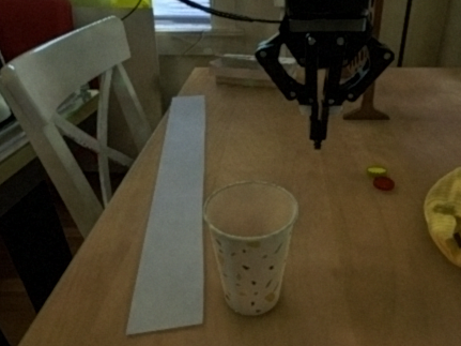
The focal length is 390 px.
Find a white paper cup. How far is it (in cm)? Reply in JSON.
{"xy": [257, 242], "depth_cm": 33.0}
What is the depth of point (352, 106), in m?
0.862
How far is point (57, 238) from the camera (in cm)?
85.0
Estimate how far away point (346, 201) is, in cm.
55.7
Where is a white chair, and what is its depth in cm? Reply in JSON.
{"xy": [57, 71], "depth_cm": 70.7}
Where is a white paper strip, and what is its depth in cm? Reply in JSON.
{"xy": [158, 298], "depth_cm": 40.9}
